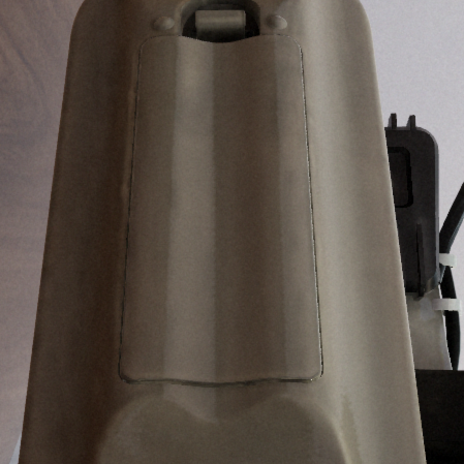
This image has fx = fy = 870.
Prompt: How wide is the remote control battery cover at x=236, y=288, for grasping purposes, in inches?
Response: About 0.9 inches.

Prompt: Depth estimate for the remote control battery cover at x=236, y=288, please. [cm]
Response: About 10.7 centimetres.

